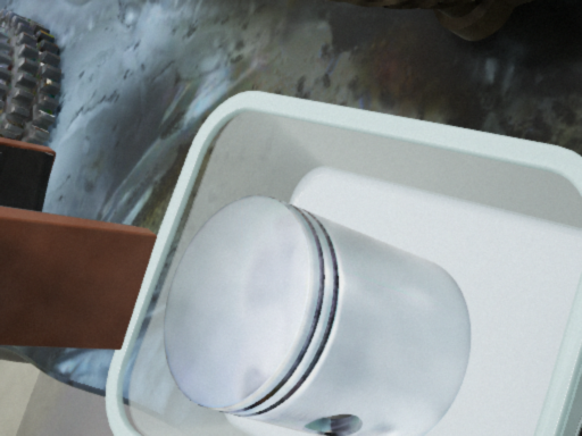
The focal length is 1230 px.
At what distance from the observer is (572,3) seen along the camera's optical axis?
0.345 metres

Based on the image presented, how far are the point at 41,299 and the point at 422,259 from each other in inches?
5.05

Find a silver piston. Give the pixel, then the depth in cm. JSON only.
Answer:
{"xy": [257, 294], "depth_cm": 30.3}

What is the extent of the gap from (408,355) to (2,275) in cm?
11.7

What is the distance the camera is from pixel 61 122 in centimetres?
54.0

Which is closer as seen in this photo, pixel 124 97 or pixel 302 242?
pixel 302 242

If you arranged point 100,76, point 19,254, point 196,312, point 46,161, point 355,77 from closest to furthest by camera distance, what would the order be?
point 19,254 < point 46,161 < point 196,312 < point 355,77 < point 100,76

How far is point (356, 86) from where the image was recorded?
15.84 inches

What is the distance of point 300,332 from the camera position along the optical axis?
0.958 feet

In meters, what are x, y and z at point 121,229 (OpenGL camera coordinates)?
(-0.035, -0.002, -0.254)

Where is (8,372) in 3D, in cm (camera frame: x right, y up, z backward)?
(-43.4, -23.9, -189.6)

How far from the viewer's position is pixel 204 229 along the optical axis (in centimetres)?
33.0

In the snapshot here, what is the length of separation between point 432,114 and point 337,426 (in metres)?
0.102

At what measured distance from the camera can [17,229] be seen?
23.8cm

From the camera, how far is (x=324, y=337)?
29.8 centimetres

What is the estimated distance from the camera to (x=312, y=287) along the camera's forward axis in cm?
29.4

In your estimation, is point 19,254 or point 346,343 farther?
point 346,343

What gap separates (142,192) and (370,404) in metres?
0.188
